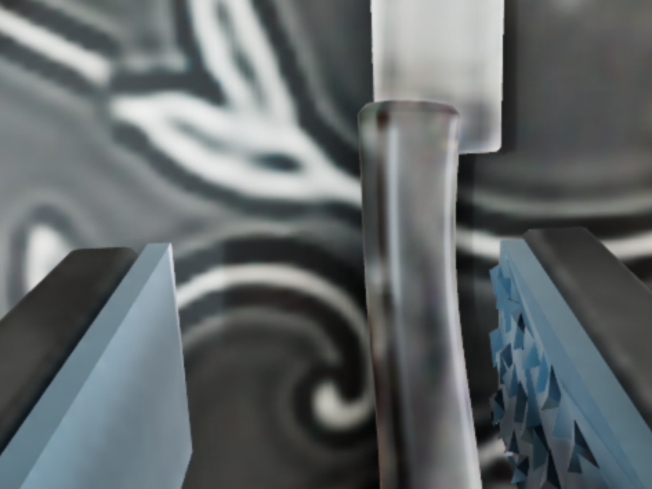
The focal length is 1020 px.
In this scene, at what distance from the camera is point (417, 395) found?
0.108 metres

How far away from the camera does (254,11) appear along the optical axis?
0.384 feet

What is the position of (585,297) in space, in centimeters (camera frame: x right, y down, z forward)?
(1.8, 0.4, 7.0)

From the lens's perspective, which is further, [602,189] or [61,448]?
[602,189]

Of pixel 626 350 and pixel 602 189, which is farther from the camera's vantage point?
pixel 602 189

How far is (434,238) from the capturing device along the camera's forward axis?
4.26 inches

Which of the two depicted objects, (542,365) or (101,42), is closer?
(542,365)

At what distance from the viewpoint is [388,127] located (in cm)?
10.8

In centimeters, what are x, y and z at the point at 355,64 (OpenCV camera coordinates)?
(0.3, -2.0, 11.7)

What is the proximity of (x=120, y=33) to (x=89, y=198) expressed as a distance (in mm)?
19

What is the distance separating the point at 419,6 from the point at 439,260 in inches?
1.07

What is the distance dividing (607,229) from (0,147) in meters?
0.070

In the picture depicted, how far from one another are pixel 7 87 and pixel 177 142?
2.0 cm

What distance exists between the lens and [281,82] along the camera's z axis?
0.384 feet

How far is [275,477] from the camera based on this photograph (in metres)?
0.118

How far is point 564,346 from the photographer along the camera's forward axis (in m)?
0.063

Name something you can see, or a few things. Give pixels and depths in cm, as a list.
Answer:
- knife (408,126): 10.7 cm

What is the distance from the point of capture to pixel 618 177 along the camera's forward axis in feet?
0.381
